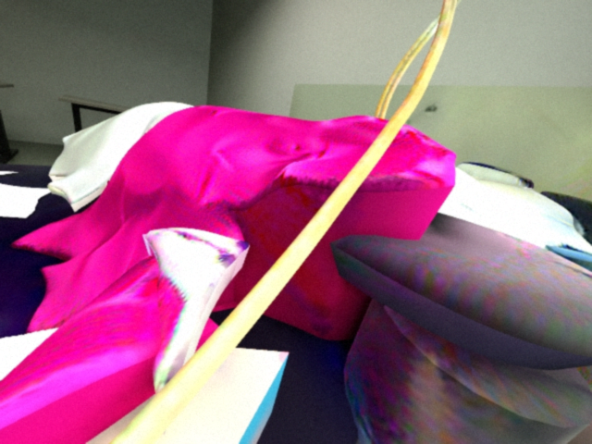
Between the spot at pixel (453, 375) and the spot at pixel (199, 302), which is at greater depth?
A: the spot at pixel (453, 375)
B: the spot at pixel (199, 302)
Answer: A: the spot at pixel (453, 375)
Depth estimate for the spot at pixel (260, 191), please.
A: 173.1 cm
B: 81.3 cm
C: 17.9 cm
D: 38.1 cm
Answer: C: 17.9 cm
Please report the distance between the lens and the spot at pixel (516, 372).
A: 13.5 cm
B: 6.5 cm
Answer: A: 13.5 cm
Measure the spot at pixel (516, 372) to the spot at pixel (372, 368), straight line.
A: 4.0 cm
B: 8.3 cm
Answer: B: 8.3 cm
Need depth of the spot at pixel (499, 359) from the camera.
A: 8.1 cm
B: 13.9 cm
Answer: B: 13.9 cm
Quick one: depth of the spot at pixel (372, 368)?
A: 7.6 cm
B: 11.3 cm
C: 16.7 cm
D: 5.1 cm
Answer: C: 16.7 cm
From where this photo was taken, how far away is the spot at pixel (55, 301)?
A: 19.9 cm
B: 11.9 cm
Answer: A: 19.9 cm
I want to know how far the spot at pixel (453, 375) is from the spot at pixel (260, 191).
A: 16.6 cm
B: 46.6 cm
C: 27.8 cm
Answer: A: 16.6 cm
